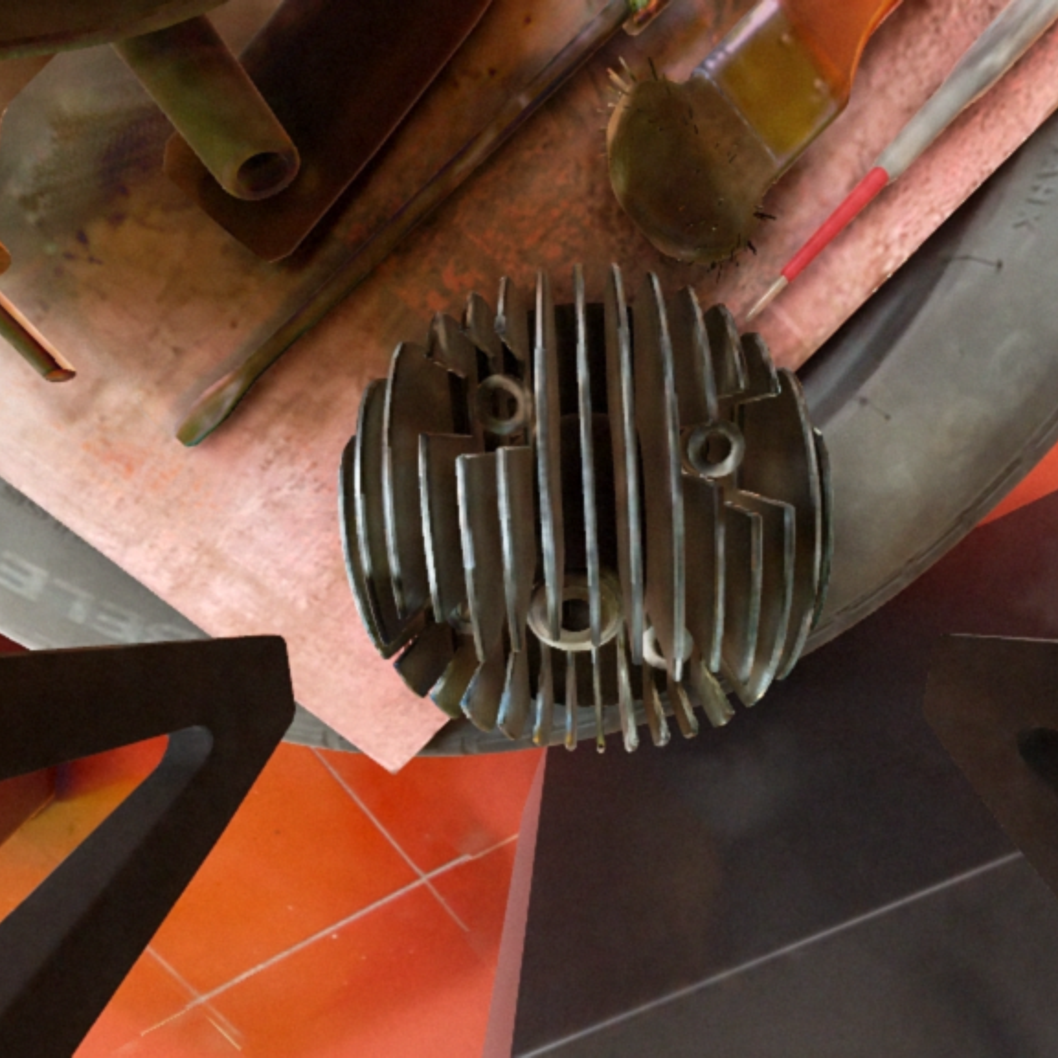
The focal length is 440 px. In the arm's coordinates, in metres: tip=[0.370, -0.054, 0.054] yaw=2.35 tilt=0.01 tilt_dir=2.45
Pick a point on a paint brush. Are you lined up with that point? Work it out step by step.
Paint brush: at (689, 186)
Spot straight below the gripper: (597, 568)
Gap right in the picture ≈ 0.021 m
Gap up in the picture ≈ 0.096 m
Picture right, in the arm's axes = (cos(yaw), sin(yaw)) = (cos(2.35), sin(2.35)) = (-0.703, 0.711)
Picture up, in the arm's axes = (-sin(yaw), cos(yaw)) = (-0.711, -0.703)
Move = gap right · picture right + gap up · picture up = 0.021 · (-0.703, 0.711) + 0.096 · (-0.711, -0.703) = (-0.083, -0.053) m
New position = tip + move = (0.370, -0.054) + (-0.083, -0.053) = (0.287, -0.107) m
Length of the move = √((-0.083)² + (-0.053)²) = 0.098 m
Lined up (within 0.02 m)? 0.098 ≥ 0.02, so no
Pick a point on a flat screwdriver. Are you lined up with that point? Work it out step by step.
Flat screwdriver: at (239, 384)
Spot straight below the gripper: (597, 568)
Gap right in the picture ≈ -0.113 m
Gap up in the picture ≈ 0.053 m
Picture right, in the arm's axes = (cos(yaw), sin(yaw)) = (cos(2.35), sin(2.35)) = (-0.703, 0.711)
Picture up, in the arm's axes = (-sin(yaw), cos(yaw)) = (-0.711, -0.703)
Move = gap right · picture right + gap up · picture up = -0.113 · (-0.703, 0.711) + 0.053 · (-0.711, -0.703) = (0.042, -0.118) m
New position = tip + move = (0.370, -0.054) + (0.042, -0.118) = (0.412, -0.172) m
Length of the move = √(0.042² + (-0.118)²) = 0.125 m
Lined up (within 0.02 m)? 0.125 ≥ 0.02, so no
